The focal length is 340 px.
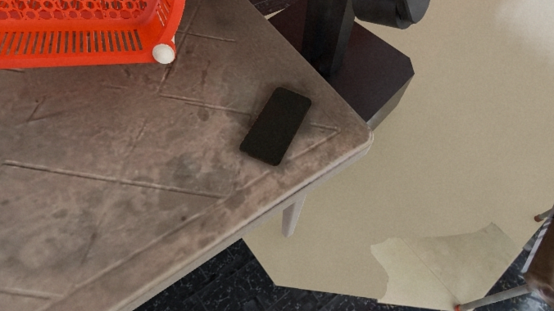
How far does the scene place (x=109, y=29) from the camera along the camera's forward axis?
1.436 feet

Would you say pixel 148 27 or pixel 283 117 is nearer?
pixel 148 27

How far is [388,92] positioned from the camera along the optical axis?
125.0cm

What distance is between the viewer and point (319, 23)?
3.804 ft

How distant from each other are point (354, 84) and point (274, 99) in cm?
71.0

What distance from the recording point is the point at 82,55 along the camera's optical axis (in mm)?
406

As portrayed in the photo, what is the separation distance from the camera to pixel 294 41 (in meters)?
1.363

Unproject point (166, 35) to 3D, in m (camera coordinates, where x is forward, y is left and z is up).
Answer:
(0.407, 0.119, 0.136)

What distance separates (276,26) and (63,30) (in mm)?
1075

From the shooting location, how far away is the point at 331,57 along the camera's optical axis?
120.0 cm

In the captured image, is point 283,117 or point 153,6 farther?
point 283,117

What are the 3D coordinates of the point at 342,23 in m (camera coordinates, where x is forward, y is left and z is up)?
(1.067, -0.218, 0.423)

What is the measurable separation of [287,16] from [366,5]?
0.945 m

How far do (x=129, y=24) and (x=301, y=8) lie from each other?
3.824 ft

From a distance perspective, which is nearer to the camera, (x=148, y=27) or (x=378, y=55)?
(x=148, y=27)

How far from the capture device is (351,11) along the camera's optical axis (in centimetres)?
106.4

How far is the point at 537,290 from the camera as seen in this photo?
724 millimetres
